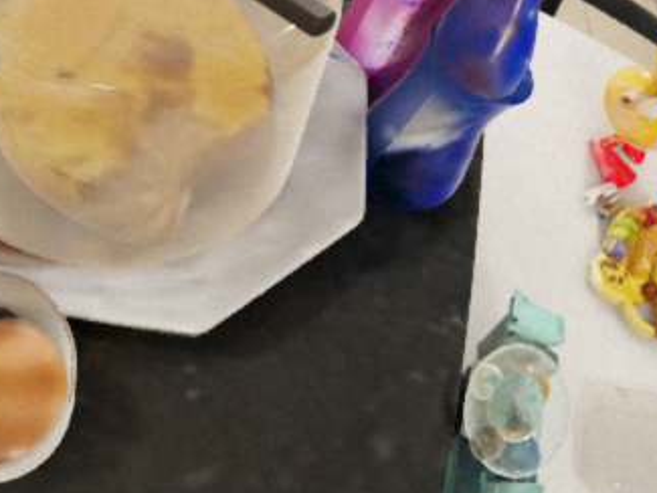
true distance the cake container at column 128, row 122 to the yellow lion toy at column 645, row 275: 485mm
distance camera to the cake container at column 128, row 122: 219mm
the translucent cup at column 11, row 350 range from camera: 243mm
